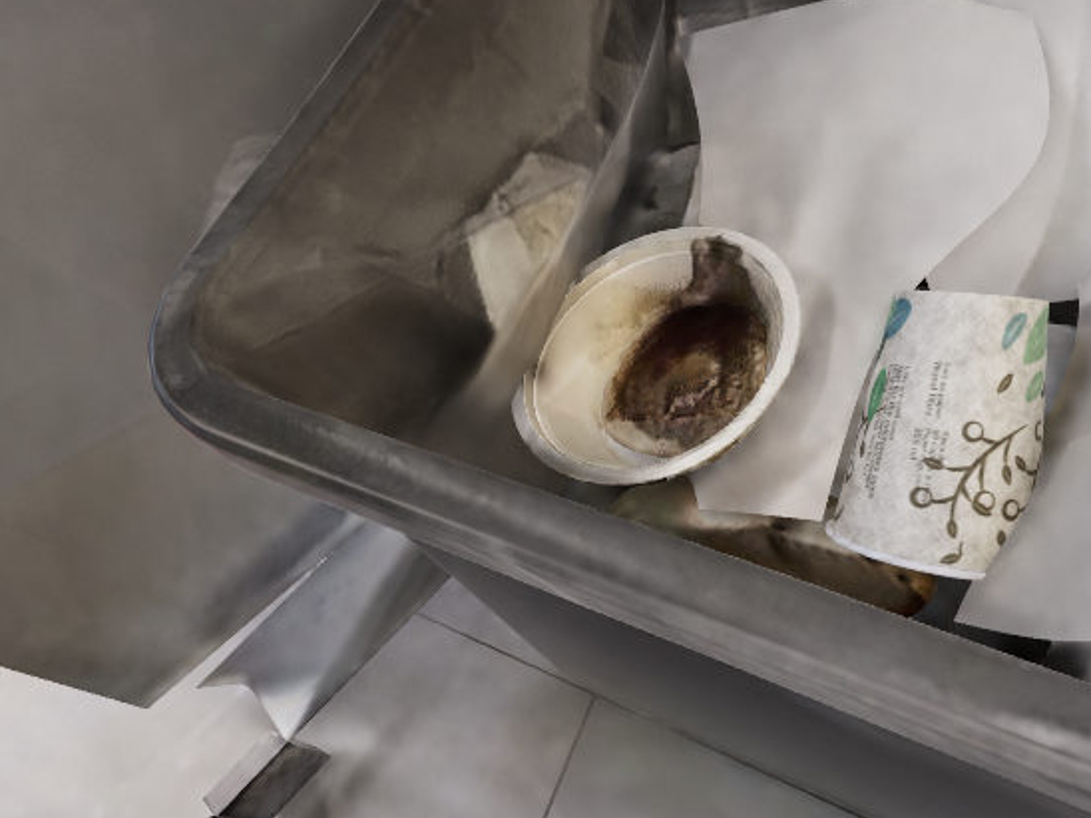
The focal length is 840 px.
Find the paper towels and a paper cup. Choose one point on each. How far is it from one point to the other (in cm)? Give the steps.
Paper towels: pixel (1004, 66), depth ≈ 36.5 cm
Paper cup: pixel (976, 452), depth ≈ 33.8 cm
Gap across the image ≈ 16.8 cm
Depth gap = 36.5 - 33.8 = 2.7 cm
Total distance = sqrt(gap across the image^2 + depth gap^2) = sqrt(16.8^2 + 2.7^2) = 17.0 cm
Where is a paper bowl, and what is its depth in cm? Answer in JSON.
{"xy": [697, 307], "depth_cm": 45.9}
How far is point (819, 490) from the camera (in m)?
0.378
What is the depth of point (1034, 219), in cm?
40.0
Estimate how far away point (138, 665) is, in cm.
65.2
